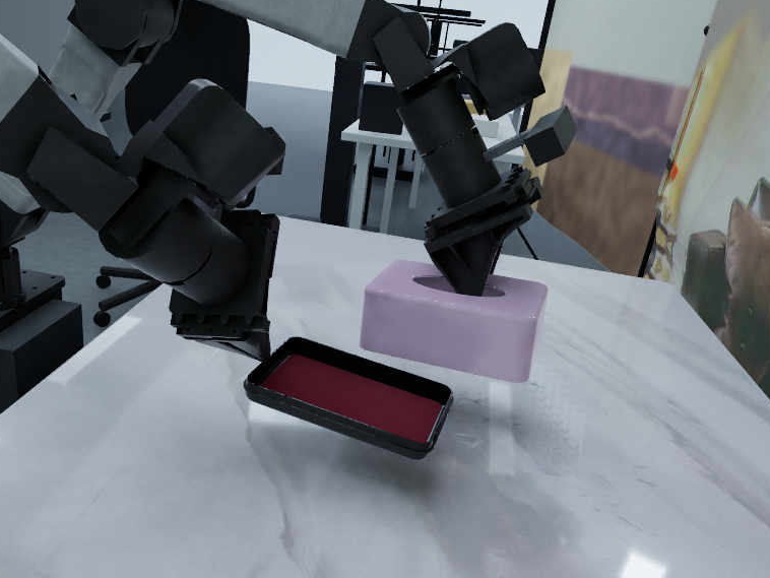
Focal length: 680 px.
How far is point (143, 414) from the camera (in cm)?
63.3
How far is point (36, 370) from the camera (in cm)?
77.1
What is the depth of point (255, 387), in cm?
55.2
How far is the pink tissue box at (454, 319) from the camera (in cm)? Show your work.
Physical span ~ 16.2 cm
Edge pixels: (362, 305), (541, 334)
Span in the image = sqrt((541 - 362)**2 + (334 - 305)**2) = 181 px
Depth = focal length * physical span / span in the image = 680 * 16.2 / 181 = 60.9 cm
